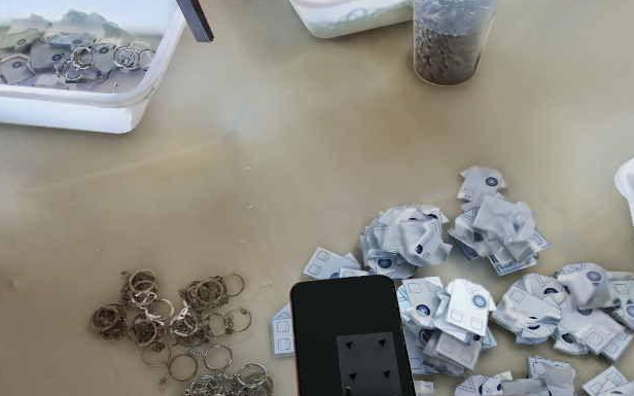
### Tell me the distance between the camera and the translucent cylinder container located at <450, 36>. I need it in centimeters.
73.2cm.

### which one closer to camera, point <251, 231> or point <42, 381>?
Point <42, 381>.

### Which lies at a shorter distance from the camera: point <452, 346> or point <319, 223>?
Point <452, 346>.

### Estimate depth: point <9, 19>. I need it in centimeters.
88.6cm.

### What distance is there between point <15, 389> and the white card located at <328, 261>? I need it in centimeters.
29.9cm.

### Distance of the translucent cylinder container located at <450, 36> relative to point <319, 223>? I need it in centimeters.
24.3cm.

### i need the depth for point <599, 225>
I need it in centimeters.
66.3cm.

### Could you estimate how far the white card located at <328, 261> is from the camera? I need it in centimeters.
64.0cm.

